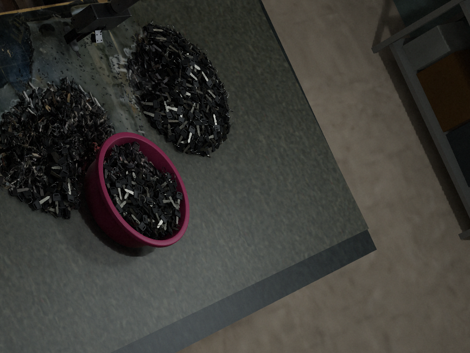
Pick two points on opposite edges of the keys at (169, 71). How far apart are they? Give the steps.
Real size ≈ 42.7 cm
Endpoints: (144, 25), (213, 151)
Size in the image = √((213 − 144)² + (151 − 25)²) = 144 px
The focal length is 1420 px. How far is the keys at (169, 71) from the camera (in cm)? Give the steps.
Depth = focal length × real size ÷ size in the image = 1420 × 42.7 ÷ 144 = 421.1 cm
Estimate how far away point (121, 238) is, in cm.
374.4
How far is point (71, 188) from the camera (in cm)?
367.6
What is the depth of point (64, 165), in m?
3.68
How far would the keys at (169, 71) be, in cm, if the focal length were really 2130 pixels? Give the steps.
Depth = focal length × real size ÷ size in the image = 2130 × 42.7 ÷ 144 = 631.6 cm
